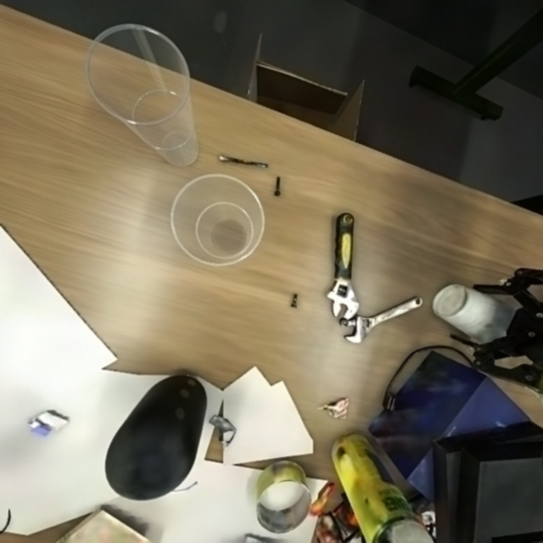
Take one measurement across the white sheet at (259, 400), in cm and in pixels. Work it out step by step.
Real size ≈ 15.2 cm
Opposite edges: (255, 366), (268, 458)
Size in pixels = √((268 - 255)² + (458 - 366)²) = 93 px
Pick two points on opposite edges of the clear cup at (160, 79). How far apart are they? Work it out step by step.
Real size ≈ 8.4 cm
Opposite edges: (125, 123), (182, 54)
Size in pixels = √((182 - 125)² + (123 - 54)²) = 89 px
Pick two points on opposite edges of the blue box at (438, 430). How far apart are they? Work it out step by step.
Real size ≈ 17.7 cm
Opposite edges: (399, 470), (490, 379)
Size in pixels = √((490 - 399)² + (470 - 379)²) = 129 px
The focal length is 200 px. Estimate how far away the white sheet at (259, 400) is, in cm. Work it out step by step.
Depth = focal length × real size / size in pixels = 200 × 15.2 / 93 = 32.7 cm
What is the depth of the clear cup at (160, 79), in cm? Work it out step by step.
Depth = focal length × real size / size in pixels = 200 × 8.4 / 89 = 18.9 cm
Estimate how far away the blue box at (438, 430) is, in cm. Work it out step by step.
Depth = focal length × real size / size in pixels = 200 × 17.7 / 129 = 27.4 cm
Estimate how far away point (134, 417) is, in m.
0.20
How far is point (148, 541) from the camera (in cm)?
27.6
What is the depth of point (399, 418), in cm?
31.1
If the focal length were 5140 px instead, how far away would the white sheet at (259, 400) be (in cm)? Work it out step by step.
Depth = focal length × real size / size in pixels = 5140 × 15.2 / 93 = 840.1 cm
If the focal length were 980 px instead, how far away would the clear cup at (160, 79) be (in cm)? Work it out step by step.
Depth = focal length × real size / size in pixels = 980 × 8.4 / 89 = 92.5 cm
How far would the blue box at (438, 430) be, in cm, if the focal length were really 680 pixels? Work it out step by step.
Depth = focal length × real size / size in pixels = 680 × 17.7 / 129 = 93.3 cm
